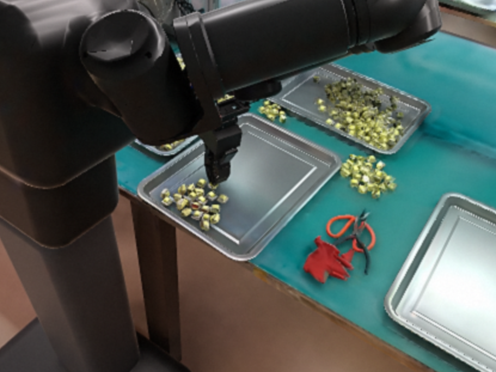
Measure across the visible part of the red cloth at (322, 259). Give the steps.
Real size ≈ 6.8 cm
Edges: (309, 254), (345, 269)
Size in pixels = √((345 − 309)² + (269 − 254)²) = 39 px
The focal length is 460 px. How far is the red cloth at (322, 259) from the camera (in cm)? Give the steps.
Depth = focal length × real size / size in pixels = 460 × 6.8 / 39 = 80.2 cm
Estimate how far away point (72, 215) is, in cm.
67.0
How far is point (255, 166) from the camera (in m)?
1.026
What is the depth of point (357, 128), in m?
1.121
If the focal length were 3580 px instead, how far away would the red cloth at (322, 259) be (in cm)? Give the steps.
Depth = focal length × real size / size in pixels = 3580 × 6.8 / 39 = 624.2 cm
